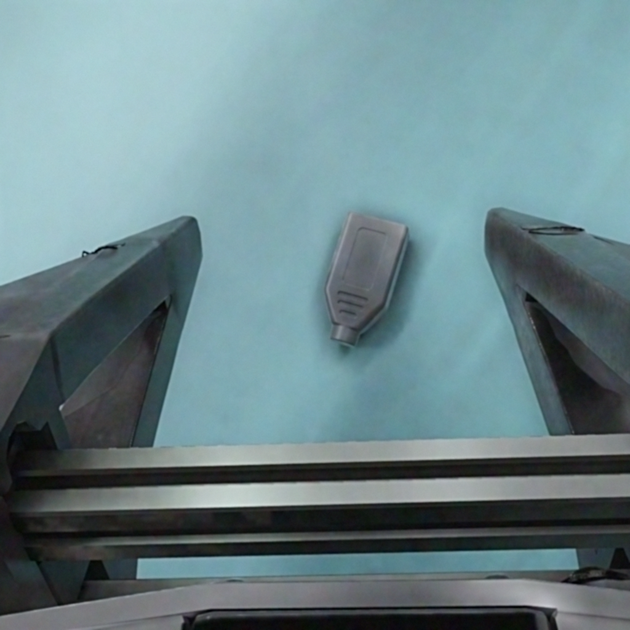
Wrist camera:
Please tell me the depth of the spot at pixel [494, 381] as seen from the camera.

0.198 m

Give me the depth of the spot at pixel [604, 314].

0.105 m

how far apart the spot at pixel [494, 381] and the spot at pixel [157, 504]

0.130 m

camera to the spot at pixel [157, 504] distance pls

0.087 m

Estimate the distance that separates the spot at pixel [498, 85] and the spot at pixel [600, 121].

0.030 m

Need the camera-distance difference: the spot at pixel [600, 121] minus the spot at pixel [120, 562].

0.080 m

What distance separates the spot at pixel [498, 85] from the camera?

0.213 m

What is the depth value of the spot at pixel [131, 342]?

0.145 m

